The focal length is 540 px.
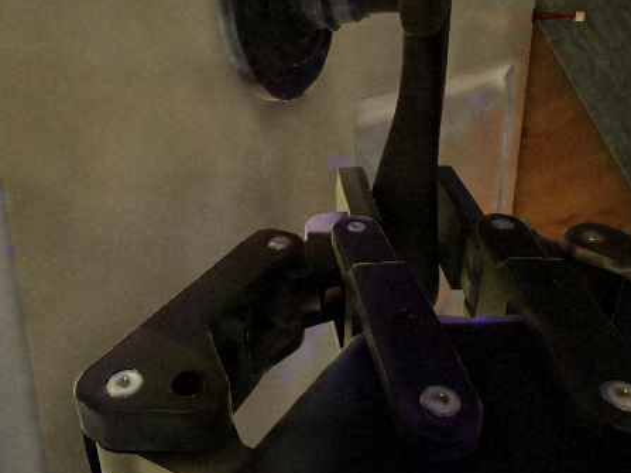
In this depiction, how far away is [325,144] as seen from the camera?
0.726 ft

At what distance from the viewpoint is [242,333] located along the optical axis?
108 mm

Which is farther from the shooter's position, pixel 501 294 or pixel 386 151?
pixel 386 151

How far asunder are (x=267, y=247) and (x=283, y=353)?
2.5 centimetres

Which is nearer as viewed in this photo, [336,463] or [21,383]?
[336,463]

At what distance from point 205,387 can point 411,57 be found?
112 millimetres

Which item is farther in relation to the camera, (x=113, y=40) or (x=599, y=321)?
(x=113, y=40)

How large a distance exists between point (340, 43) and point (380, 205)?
94 millimetres

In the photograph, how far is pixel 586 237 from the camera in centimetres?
12.4

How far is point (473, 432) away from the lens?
2.87 inches

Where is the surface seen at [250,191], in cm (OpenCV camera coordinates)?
(-2.1, -1.5, 17.5)

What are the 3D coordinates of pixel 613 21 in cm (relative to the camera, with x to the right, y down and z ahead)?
(48.8, -35.2, 88.1)

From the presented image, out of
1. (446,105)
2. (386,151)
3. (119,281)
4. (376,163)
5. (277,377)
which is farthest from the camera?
(446,105)

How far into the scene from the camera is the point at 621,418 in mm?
74

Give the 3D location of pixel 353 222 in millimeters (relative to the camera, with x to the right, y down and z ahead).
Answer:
(9, -3, 129)

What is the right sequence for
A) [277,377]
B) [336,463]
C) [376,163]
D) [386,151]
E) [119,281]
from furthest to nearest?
[376,163], [277,377], [386,151], [119,281], [336,463]

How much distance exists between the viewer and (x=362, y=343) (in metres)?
0.097

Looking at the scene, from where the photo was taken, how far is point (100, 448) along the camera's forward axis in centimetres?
8.5

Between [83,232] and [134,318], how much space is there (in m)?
0.029

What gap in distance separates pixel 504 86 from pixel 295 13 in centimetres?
66.4

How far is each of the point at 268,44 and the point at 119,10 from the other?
5.3 centimetres

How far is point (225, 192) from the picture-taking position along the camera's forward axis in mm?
162

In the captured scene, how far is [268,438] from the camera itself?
8.1 cm
